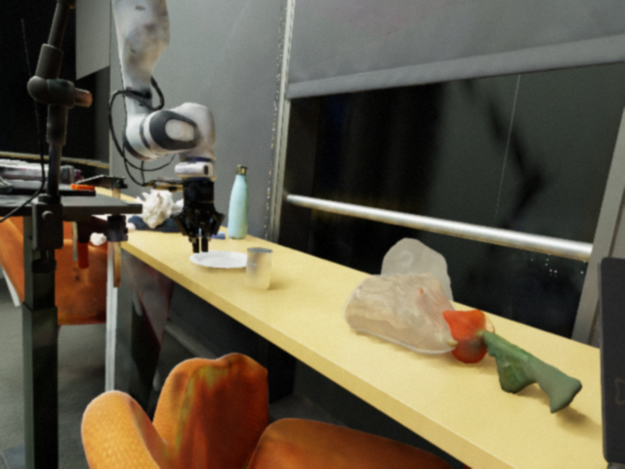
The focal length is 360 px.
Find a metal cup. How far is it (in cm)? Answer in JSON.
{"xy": [258, 261], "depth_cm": 77.7}
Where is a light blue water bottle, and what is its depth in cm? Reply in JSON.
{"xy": [239, 216], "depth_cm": 130.1}
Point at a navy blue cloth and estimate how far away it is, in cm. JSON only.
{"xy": [137, 220], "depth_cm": 128.4}
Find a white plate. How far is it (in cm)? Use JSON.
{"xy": [227, 257], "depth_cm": 103.5}
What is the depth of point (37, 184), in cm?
66.8
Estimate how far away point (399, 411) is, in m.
0.44
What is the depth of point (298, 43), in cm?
126.4
